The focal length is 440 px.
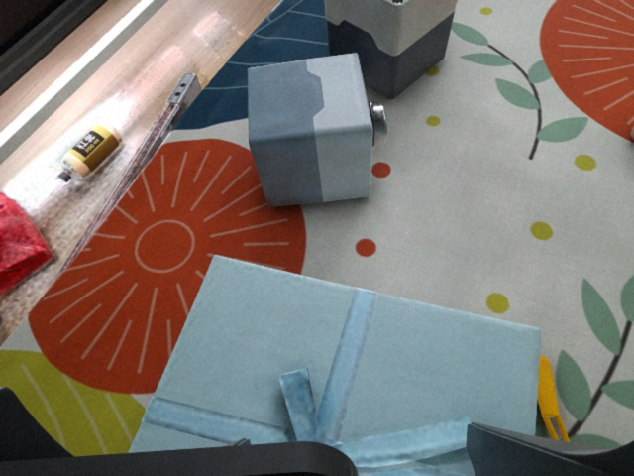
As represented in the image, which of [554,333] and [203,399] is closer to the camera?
[203,399]

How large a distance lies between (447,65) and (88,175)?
1242mm

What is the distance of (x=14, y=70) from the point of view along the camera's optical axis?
5.217 feet

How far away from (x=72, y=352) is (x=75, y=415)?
38 millimetres

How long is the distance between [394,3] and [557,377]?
25.0 centimetres

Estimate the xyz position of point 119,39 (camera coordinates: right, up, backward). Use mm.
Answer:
(-649, 652, -1449)

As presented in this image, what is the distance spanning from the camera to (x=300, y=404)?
168 mm

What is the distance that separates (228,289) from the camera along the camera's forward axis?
0.205 m

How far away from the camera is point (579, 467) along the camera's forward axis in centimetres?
8.0

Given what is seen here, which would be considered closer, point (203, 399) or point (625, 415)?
point (203, 399)

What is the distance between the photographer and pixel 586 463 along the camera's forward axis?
0.260 feet

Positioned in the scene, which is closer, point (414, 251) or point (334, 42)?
point (414, 251)

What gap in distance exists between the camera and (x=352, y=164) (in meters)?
0.277

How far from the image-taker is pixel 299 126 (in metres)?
0.257

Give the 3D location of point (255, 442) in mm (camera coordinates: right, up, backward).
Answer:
(-24, -79, -171)

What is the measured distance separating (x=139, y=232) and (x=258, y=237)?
0.085 metres

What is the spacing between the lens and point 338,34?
349mm
